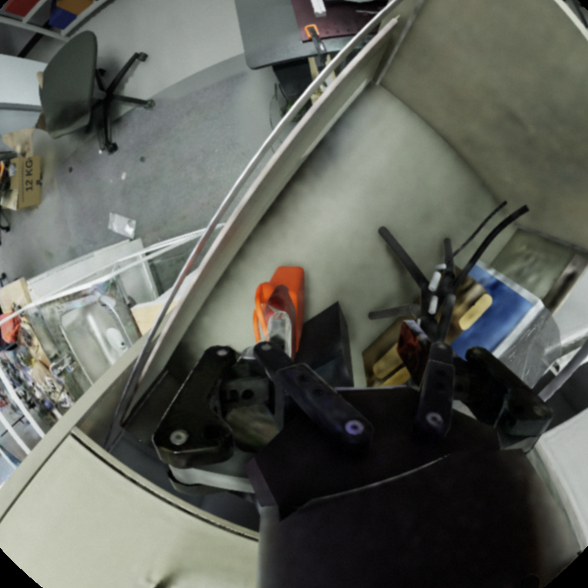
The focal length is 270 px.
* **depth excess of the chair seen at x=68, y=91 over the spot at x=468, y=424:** 68.4 cm.
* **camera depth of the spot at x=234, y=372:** 10.6 cm.
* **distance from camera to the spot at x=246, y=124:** 121.0 cm.
